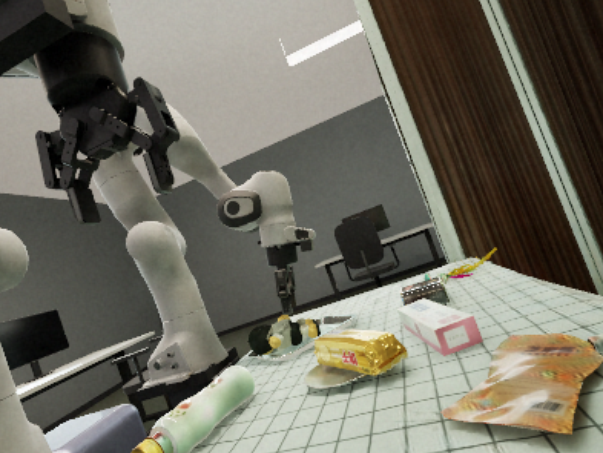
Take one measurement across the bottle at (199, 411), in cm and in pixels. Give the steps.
True size ≈ 5.6 cm
Edge pixels: (189, 397), (212, 429)
Apparent size = √((212 - 189)² + (429 - 397)²) = 39 px
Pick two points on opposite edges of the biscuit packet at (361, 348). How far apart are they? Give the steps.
True size ≈ 6.5 cm
Edge pixels: (361, 330), (361, 372)
Apparent size = 372 - 330 = 42 px
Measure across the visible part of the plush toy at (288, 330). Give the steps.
True size ≈ 16.8 cm
Edge pixels: (250, 347), (314, 319)
Apparent size = √((314 - 250)² + (347 - 319)²) = 70 px
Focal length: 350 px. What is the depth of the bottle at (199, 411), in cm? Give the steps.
Distance = focal length · true size / apparent size = 350 · 5.6 / 39 = 50.3 cm
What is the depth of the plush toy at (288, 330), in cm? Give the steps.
Distance = focal length · true size / apparent size = 350 · 16.8 / 70 = 84.0 cm
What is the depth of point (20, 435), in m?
0.435
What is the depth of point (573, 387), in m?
0.298
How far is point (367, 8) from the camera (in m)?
1.186
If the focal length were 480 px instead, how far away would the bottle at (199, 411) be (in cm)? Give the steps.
Distance = focal length · true size / apparent size = 480 · 5.6 / 39 = 68.9 cm
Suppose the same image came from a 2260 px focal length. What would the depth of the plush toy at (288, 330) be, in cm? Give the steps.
Distance = focal length · true size / apparent size = 2260 · 16.8 / 70 = 542.4 cm
